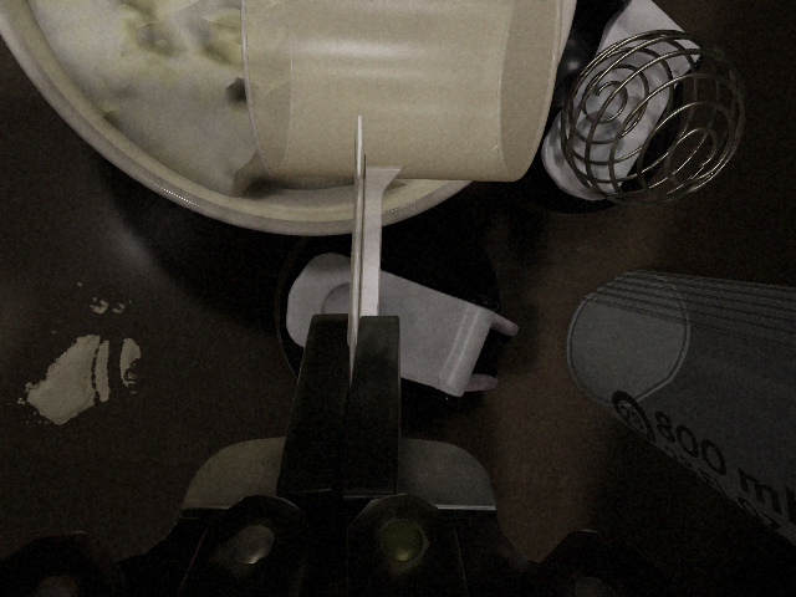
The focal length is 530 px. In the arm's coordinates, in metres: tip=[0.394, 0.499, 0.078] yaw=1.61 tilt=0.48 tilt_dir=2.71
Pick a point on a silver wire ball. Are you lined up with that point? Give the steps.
Silver wire ball: pixel (731, 69)
Where the gripper would land: (320, 289)
Offset right in the image ≈ 0.114 m
Offset up in the image ≈ 0.066 m
Image right, in the arm's axes = (cos(yaw), sin(yaw)) = (cos(1.61), sin(1.61)) = (-0.039, 0.999)
Image up, in the arm's axes = (-sin(yaw), cos(yaw)) = (-0.999, -0.039)
Move = offset right × image right + offset up × image up = 0.114 × (-0.039, 0.999) + 0.066 × (-0.999, -0.039) = (-0.070, 0.111) m
Goal = tip + move = (0.394, 0.499) + (-0.070, 0.111) = (0.324, 0.610) m
Distance to move = √((-0.070)² + 0.111²) = 0.131 m
Lined up (within 0.02 m)? 0.131 ≥ 0.02, so no
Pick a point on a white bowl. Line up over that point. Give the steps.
White bowl: pixel (23, 45)
Where the gripper would land: (320, 289)
Offset right in the image ≈ -0.072 m
Offset up in the image ≈ 0.067 m
Image right, in the arm's axes = (cos(yaw), sin(yaw)) = (cos(1.61), sin(1.61)) = (-0.039, 0.999)
Image up, in the arm's axes = (-sin(yaw), cos(yaw)) = (-0.999, -0.039)
Move = offset right × image right + offset up × image up = -0.072 × (-0.039, 0.999) + 0.067 × (-0.999, -0.039) = (-0.064, -0.075) m
Goal = tip + move = (0.394, 0.499) + (-0.064, -0.075) = (0.330, 0.424) m
Distance to move = √((-0.064)² + (-0.075)²) = 0.099 m
Lined up before moving (within 0.02 m)? 0.099 ≥ 0.02, so no
